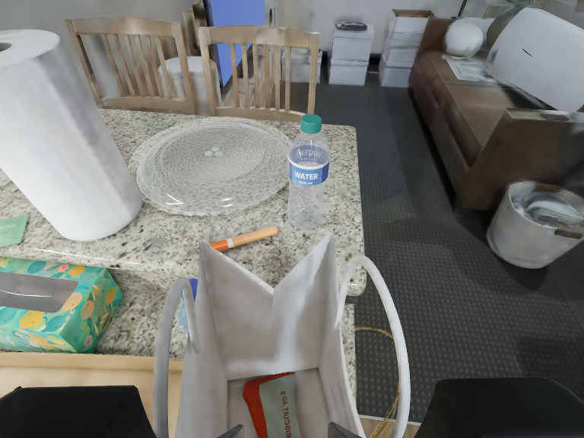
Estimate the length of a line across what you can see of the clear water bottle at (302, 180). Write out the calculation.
Real size ≈ 5.8 cm
Edge pixels: (288, 180), (326, 180)
Apparent size = 326 - 288 = 38 px
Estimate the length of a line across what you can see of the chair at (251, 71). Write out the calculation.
Real size ≈ 46.1 cm
Edge pixels: (203, 68), (316, 76)
Apparent size = sqrt((316 - 203)^2 + (76 - 68)^2) = 113 px
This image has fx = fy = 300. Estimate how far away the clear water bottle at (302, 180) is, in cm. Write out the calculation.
Depth = focal length * real size / apparent size = 300 * 5.8 / 38 = 45.8 cm
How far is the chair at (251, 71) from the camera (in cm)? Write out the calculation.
Depth = focal length * real size / apparent size = 300 * 46.1 / 113 = 122.4 cm
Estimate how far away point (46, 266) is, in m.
0.51
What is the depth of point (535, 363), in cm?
131.1
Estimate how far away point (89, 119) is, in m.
0.42
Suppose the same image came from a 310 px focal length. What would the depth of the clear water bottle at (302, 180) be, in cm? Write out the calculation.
Depth = focal length * real size / apparent size = 310 * 5.8 / 38 = 47.3 cm
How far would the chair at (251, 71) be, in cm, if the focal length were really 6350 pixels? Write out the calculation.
Depth = focal length * real size / apparent size = 6350 * 46.1 / 113 = 2590.6 cm
